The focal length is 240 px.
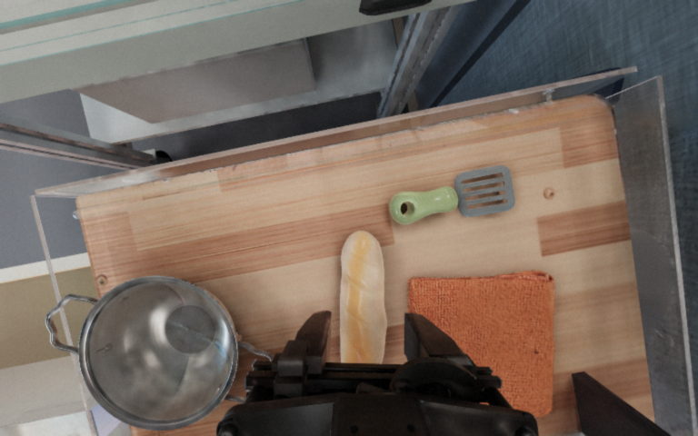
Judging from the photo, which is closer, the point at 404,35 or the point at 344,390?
the point at 344,390

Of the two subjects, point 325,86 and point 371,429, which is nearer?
point 371,429

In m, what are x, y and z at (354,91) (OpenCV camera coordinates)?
(0.012, -0.260, 0.501)

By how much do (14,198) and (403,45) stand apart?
43.05 inches

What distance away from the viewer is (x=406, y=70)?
1.217 feet

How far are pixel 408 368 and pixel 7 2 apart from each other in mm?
422

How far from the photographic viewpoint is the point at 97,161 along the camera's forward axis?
0.494 metres

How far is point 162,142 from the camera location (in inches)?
27.06

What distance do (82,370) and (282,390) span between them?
15.6 centimetres

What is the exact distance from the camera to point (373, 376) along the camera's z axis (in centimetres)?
9.6

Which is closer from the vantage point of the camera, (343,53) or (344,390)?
(344,390)

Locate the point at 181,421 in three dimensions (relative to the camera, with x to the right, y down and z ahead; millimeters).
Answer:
(-104, 127, 152)

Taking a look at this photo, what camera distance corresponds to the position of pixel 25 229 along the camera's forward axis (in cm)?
69.4

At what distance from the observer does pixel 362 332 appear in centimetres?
15.5

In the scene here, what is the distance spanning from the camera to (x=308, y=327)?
120 millimetres

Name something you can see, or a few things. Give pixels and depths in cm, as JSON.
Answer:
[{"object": "silver metal pot", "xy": [172, 348], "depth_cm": 18.0}, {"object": "bun", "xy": [368, 266], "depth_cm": 15.3}]

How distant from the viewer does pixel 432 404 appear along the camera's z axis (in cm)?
7.7
